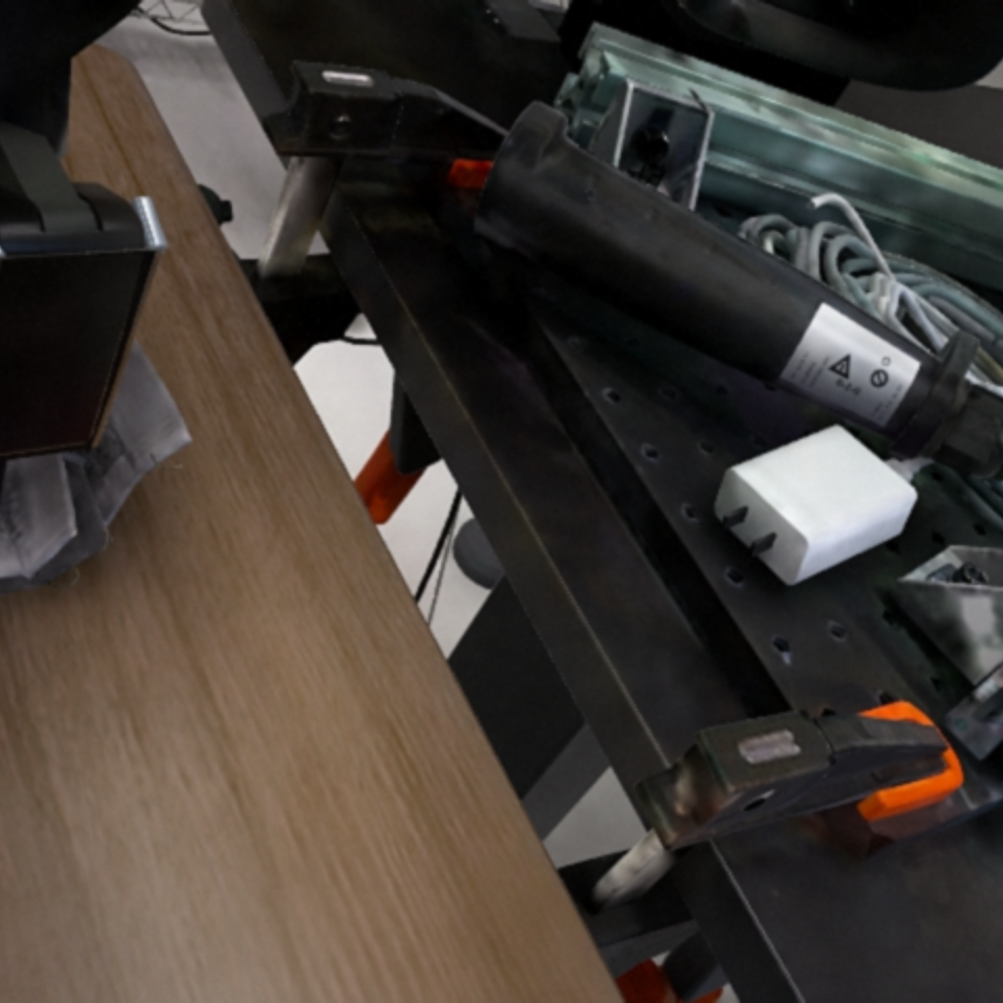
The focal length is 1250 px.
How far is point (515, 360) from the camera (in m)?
0.43
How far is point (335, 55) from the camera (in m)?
0.52
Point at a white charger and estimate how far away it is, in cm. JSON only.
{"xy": [795, 504], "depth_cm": 37.2}
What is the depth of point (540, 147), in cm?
41.6
